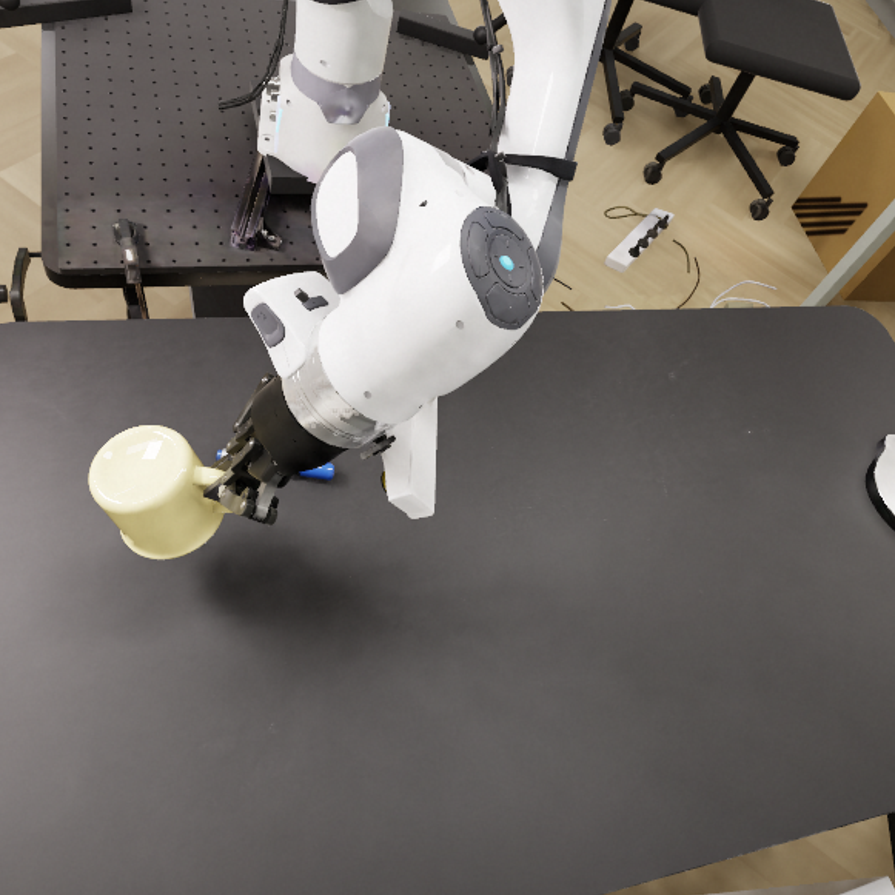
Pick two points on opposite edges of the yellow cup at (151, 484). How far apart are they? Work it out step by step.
Real size ≈ 12.1 cm
Endpoints: (108, 440), (207, 540)
Apparent size = sqrt((207 - 108)^2 + (540 - 440)^2) = 141 px
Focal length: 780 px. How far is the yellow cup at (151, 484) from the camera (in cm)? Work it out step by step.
Distance = focal length * real size / apparent size = 780 * 12.1 / 141 = 66.9 cm
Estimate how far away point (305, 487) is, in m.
0.857
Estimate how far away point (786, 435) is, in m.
1.070
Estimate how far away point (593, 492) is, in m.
0.944
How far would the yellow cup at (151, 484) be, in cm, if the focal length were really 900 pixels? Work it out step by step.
Distance = focal length * real size / apparent size = 900 * 12.1 / 141 = 77.2 cm
